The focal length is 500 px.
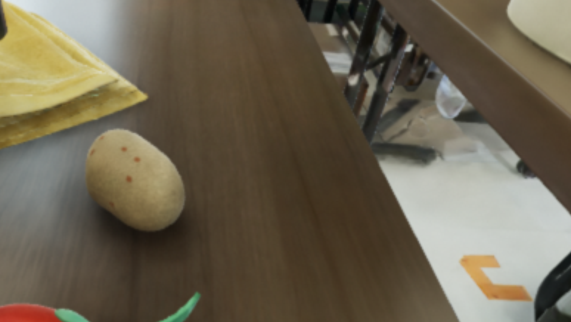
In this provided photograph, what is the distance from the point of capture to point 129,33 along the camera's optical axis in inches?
17.52

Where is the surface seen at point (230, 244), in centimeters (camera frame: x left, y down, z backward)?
(2.8, 4.2, -24.7)

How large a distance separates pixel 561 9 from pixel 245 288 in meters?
0.154

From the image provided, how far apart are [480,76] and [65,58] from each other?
0.989 feet

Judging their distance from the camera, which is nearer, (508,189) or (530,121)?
(530,121)

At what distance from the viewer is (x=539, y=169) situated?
0.122 metres

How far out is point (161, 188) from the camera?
22.8 cm

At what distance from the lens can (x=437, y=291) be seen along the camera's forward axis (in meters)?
0.249

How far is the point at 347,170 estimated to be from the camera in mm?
323

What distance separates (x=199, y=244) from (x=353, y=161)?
131mm

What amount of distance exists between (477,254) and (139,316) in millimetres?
1354

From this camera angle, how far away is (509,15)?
171 mm

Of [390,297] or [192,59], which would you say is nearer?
[390,297]

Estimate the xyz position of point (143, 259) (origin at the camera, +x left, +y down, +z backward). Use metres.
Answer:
(0.067, 0.046, -0.226)

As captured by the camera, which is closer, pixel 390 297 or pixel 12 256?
pixel 12 256

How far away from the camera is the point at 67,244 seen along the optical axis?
0.224m

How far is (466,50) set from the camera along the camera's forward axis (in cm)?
15.6
